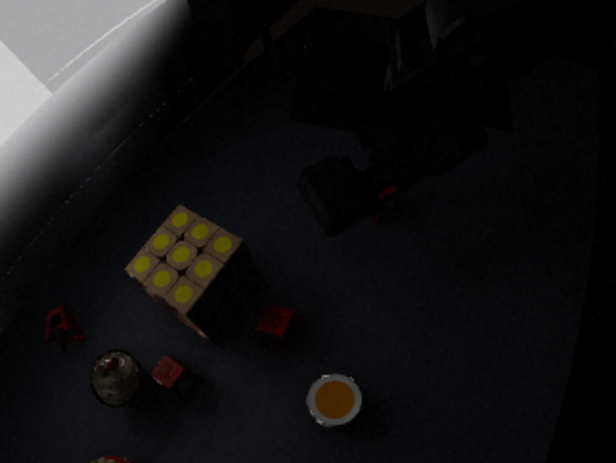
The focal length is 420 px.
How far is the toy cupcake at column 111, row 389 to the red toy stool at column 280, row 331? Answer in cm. ~16.9 centimeters.
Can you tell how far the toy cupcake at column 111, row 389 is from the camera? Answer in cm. ~34.7 centimeters.
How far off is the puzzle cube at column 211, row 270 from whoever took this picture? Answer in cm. ~36.6 centimeters.
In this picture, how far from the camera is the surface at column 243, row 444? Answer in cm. ~36.0 centimeters.
